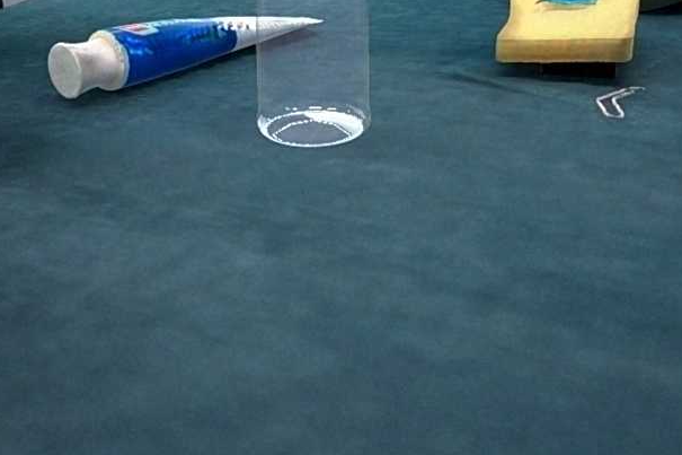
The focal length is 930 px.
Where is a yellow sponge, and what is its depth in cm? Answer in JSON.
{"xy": [557, 5], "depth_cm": 55.3}
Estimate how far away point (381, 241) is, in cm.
36.3
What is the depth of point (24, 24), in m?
0.705
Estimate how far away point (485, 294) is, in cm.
32.4
